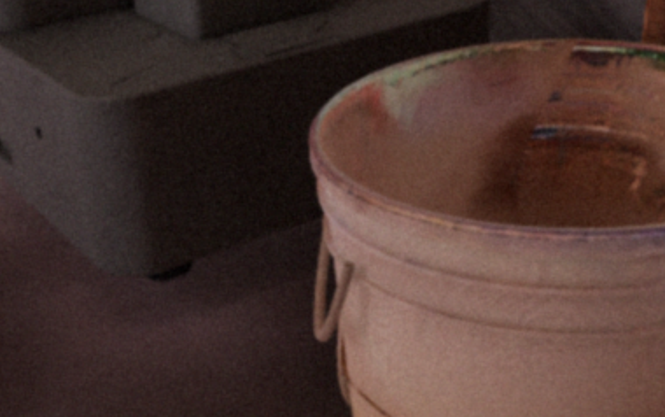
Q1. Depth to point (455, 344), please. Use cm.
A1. 61.7 cm.

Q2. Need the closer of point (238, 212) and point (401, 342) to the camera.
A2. Point (401, 342).

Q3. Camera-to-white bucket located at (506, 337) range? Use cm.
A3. 60.0 cm.

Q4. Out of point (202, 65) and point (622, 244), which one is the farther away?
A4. Point (202, 65).

